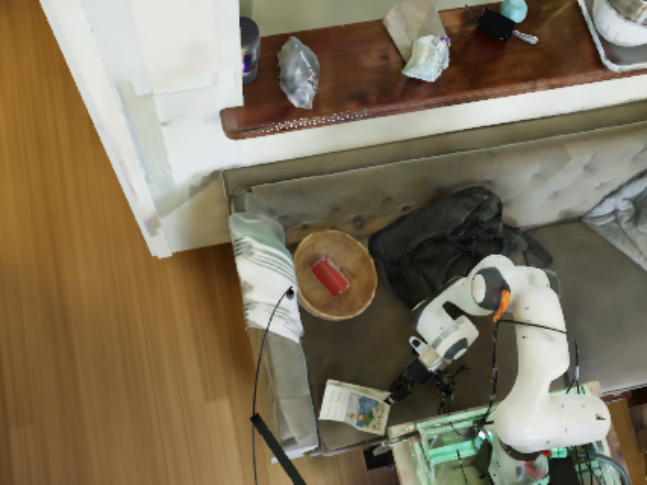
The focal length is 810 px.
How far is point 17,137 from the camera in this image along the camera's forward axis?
3105 millimetres

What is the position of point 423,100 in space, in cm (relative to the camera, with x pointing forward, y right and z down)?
(206.8, 25.7, -36.4)

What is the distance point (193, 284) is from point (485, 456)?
4.509 ft

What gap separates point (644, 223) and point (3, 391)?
2.239 meters

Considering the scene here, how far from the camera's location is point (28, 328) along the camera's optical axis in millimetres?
2888

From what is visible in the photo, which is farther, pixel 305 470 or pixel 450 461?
pixel 305 470

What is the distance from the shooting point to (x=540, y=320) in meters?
1.782

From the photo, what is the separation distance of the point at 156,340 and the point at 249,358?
13.28 inches

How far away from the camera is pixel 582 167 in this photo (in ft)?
8.306

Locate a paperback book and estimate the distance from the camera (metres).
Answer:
(373, 417), 2.383 metres

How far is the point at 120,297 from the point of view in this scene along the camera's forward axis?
2946mm

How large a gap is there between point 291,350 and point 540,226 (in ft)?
3.292

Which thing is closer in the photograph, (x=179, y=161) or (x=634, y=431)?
(x=179, y=161)

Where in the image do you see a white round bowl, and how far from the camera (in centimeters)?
(615,28), 204.8 centimeters

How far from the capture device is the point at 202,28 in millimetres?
1657

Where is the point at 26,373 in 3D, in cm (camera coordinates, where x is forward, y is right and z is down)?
(284.0, -103.7, 45.8)

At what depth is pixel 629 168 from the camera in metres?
2.577

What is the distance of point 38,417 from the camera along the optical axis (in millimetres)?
2798

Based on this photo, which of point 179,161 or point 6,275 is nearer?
point 179,161
